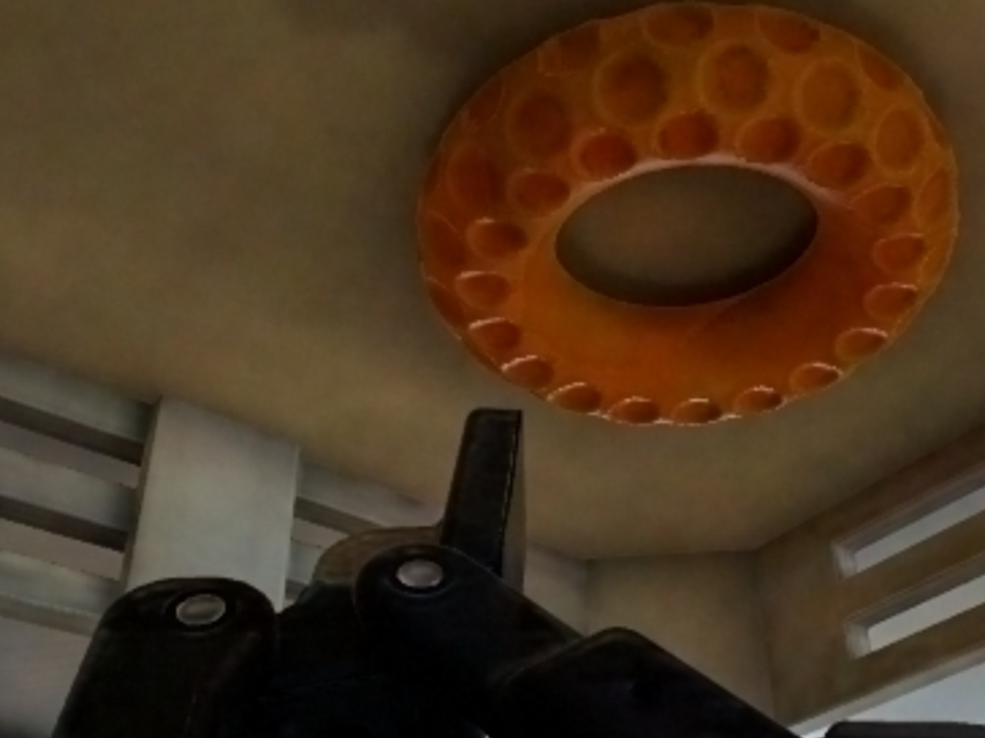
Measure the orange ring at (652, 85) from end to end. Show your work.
Actual size ≈ 8.4 cm
Opposite edges: (418, 230), (957, 196)
Apparent size = sqrt((957 - 418)^2 + (230 - 196)^2) = 540 px
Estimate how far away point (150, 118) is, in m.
0.192
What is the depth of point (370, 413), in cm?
26.1
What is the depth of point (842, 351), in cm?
21.5
